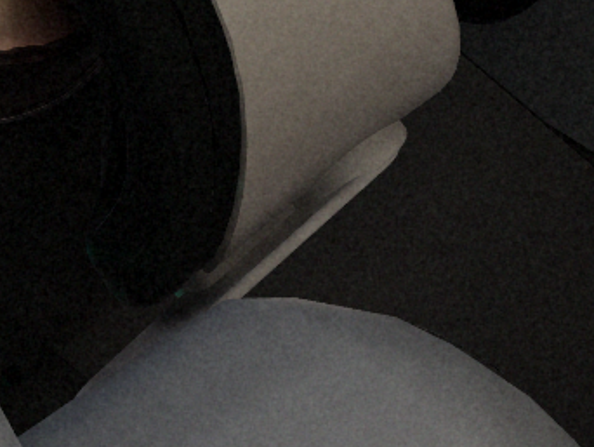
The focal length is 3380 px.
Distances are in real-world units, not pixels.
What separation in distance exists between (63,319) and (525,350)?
126mm

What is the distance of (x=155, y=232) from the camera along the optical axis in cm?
74.9

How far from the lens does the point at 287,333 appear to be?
472 mm

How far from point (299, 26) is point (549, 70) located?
927mm

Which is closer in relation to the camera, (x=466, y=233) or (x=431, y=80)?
(x=431, y=80)

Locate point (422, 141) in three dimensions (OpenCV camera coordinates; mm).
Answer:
(34, -22, 909)

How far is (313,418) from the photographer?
45.8 cm

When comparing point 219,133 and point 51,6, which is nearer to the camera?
point 219,133

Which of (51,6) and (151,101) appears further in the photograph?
(51,6)

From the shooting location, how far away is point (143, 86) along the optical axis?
735mm

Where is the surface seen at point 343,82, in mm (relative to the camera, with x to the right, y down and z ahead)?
(10, -31, 754)

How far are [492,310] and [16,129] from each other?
0.137 metres

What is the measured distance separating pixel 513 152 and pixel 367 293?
0.186ft

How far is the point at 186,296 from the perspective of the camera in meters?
0.779

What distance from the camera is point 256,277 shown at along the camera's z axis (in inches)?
29.94

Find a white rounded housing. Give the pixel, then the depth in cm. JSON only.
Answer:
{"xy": [268, 122], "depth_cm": 74.6}

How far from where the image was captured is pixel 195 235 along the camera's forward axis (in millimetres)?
749

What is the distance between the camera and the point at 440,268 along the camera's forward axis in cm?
90.7
